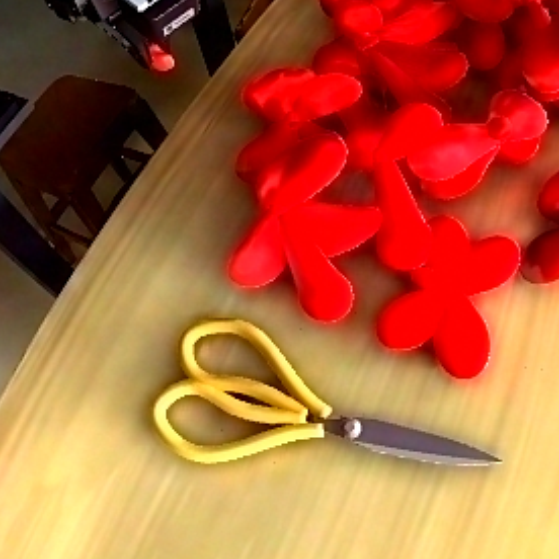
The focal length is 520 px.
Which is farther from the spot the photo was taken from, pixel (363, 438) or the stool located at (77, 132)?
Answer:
the stool located at (77, 132)
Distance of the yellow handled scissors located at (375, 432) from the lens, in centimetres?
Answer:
28.7 cm
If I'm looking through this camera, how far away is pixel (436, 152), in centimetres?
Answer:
32.3 cm
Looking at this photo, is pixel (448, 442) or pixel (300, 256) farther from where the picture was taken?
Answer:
pixel (300, 256)
